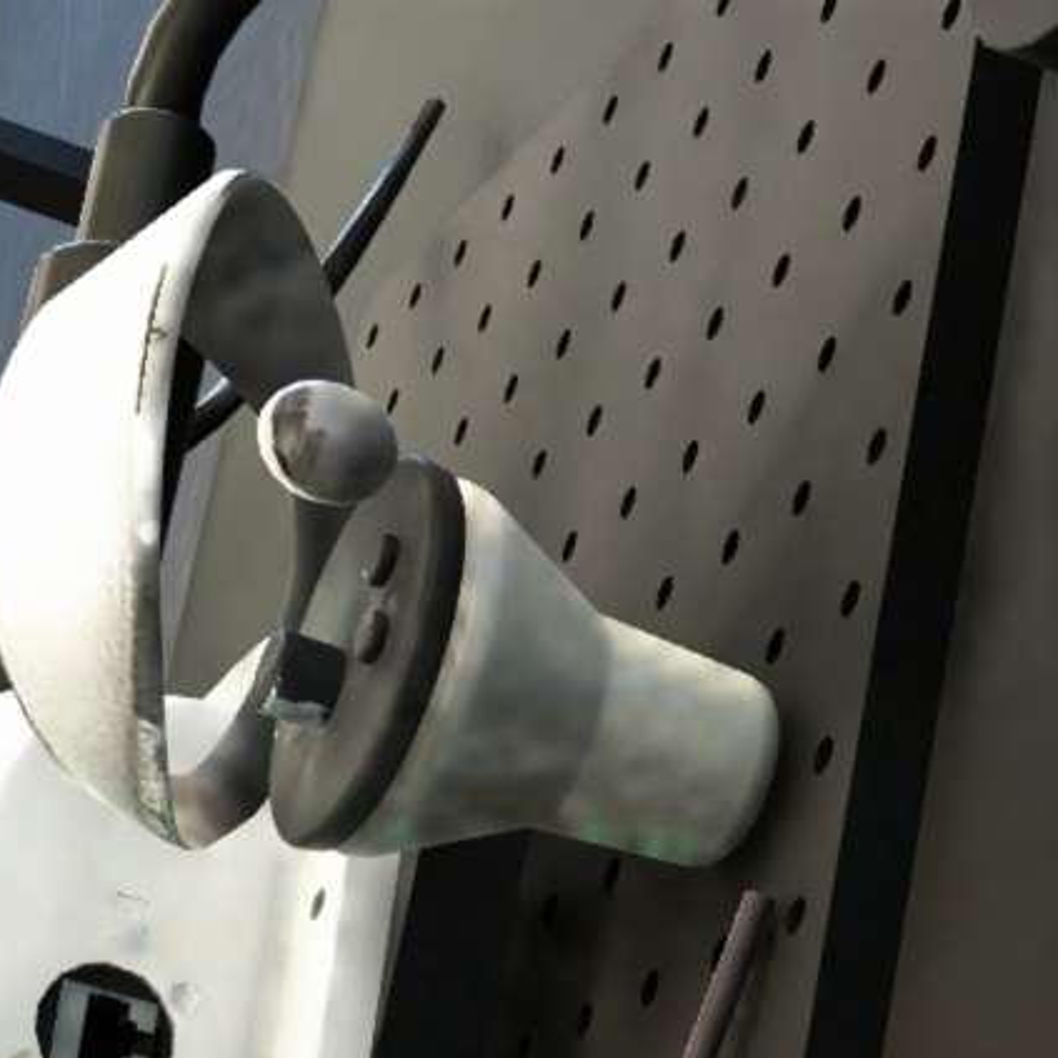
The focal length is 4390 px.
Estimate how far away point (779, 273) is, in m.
0.73
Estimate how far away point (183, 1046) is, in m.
0.71
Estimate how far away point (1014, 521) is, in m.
0.64
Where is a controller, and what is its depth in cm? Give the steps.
Pixel: (614, 741)
Edge pixels: (25, 332), (510, 830)
Size in pixels = √((510 - 25)² + (830 - 332)²) = 695 px
Real size ≈ 10.2 cm
Depth = focal length · real size / size in pixels = 4390 · 10.2 / 695 = 64.4 cm
